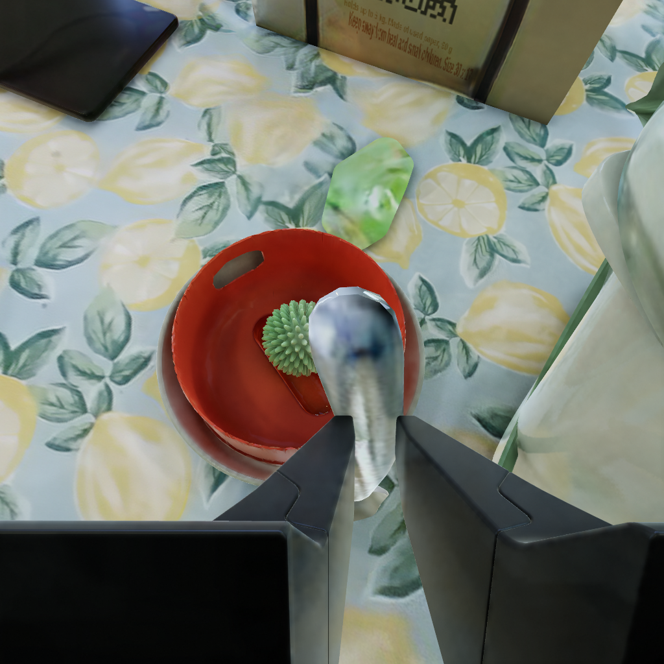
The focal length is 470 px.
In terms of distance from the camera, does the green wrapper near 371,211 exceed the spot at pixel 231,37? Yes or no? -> no
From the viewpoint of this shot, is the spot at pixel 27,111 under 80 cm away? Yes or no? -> yes
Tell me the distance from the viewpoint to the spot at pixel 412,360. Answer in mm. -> 264 mm
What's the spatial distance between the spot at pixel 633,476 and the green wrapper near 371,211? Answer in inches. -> 10.3 in
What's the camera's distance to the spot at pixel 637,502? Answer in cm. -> 15.7 cm
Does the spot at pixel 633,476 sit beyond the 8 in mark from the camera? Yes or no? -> no
